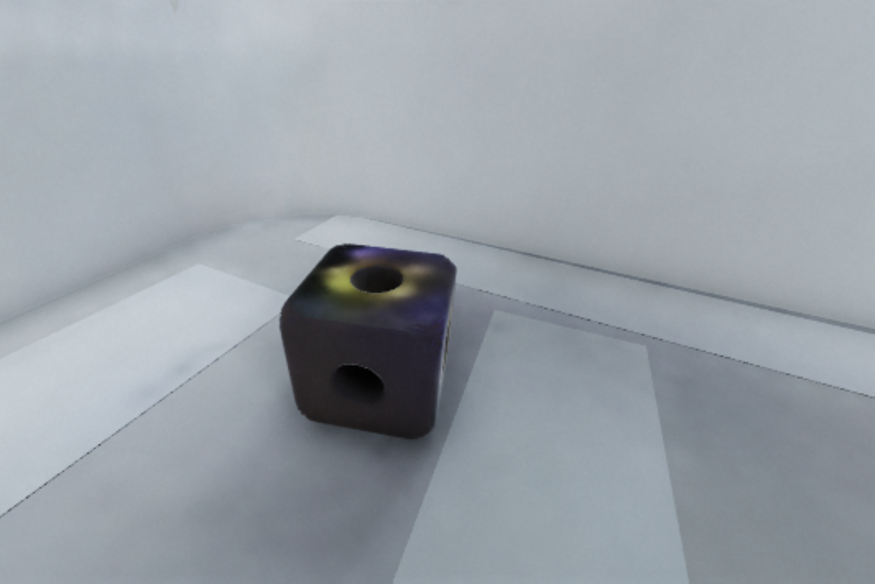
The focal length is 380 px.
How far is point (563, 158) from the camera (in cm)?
15.4
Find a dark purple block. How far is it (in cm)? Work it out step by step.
Location: (372, 374)
Opposite edges: (351, 429), (374, 246)
Size in pixels = √((374 - 351)² + (429 - 246)²) = 184 px
True size ≈ 4.4 cm
Distance from the camera = focal length · true size / size in pixels = 380 · 4.4 / 184 = 9.1 cm
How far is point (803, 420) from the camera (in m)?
0.099
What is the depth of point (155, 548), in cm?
7.0
